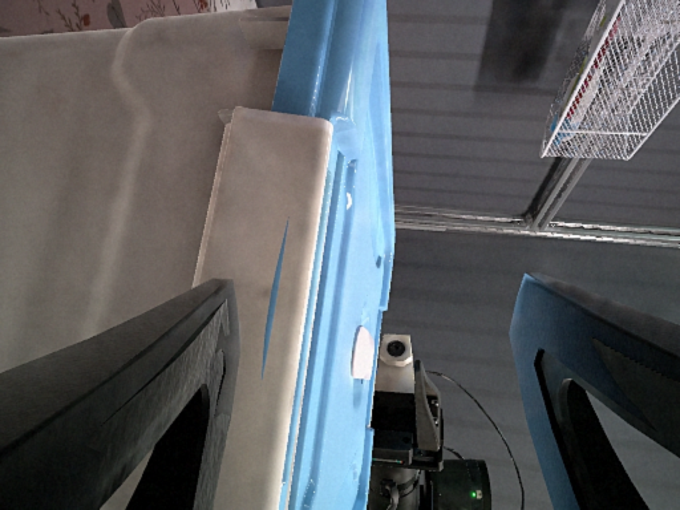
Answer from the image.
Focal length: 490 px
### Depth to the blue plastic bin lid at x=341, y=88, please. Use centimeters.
12.2 cm

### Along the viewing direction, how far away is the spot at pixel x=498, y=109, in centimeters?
72.2 cm

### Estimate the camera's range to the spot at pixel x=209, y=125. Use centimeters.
14.0 cm

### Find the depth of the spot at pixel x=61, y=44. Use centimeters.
16.3 cm

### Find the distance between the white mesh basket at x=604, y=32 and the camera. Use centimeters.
42.3 cm

